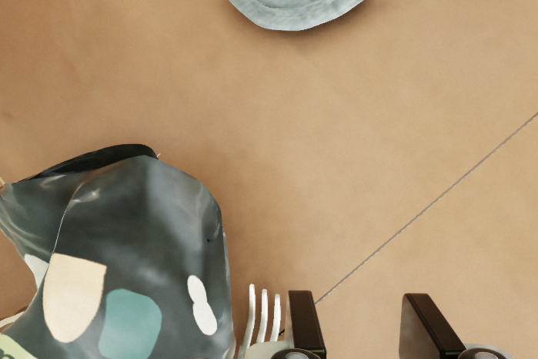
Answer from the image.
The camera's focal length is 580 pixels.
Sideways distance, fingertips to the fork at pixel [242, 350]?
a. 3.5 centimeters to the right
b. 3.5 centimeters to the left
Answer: b
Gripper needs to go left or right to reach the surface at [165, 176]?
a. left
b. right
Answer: a
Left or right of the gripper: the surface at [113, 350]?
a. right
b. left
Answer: b
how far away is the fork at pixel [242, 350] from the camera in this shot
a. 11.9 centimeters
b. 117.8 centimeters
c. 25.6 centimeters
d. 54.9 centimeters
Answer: c
